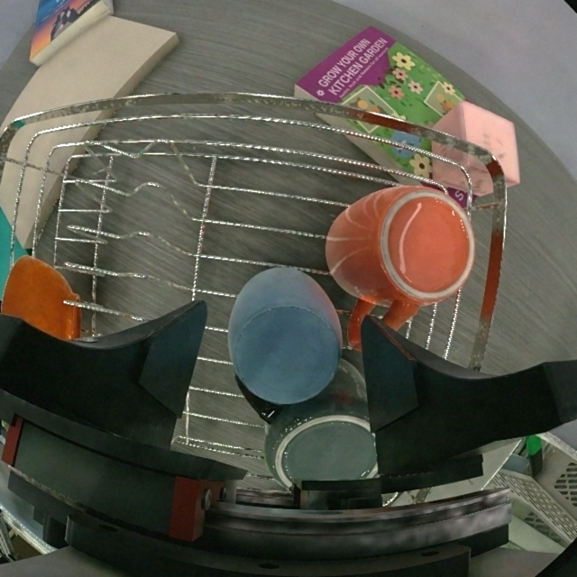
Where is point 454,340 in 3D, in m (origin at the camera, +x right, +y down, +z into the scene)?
(0.179, 0.056, 0.273)

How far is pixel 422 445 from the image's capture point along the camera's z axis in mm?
75

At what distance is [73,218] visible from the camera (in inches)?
10.21

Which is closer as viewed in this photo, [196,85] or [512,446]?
[512,446]

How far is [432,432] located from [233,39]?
0.380 metres

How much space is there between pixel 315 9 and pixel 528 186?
33.7 cm

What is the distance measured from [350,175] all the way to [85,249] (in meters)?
0.283

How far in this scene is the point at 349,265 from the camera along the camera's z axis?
0.553 ft

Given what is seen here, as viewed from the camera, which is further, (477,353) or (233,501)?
(477,353)

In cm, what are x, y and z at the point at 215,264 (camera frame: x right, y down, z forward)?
(-6.9, -2.2, 26.5)

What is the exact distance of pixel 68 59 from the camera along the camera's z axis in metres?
0.228

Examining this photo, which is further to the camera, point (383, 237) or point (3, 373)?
point (383, 237)

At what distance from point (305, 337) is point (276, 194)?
140 mm

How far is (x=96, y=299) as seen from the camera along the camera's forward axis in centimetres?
26.9

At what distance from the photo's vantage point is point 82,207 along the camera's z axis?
0.258 m

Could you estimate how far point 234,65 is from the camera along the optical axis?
0.797ft

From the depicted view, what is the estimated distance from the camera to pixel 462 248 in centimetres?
13.5
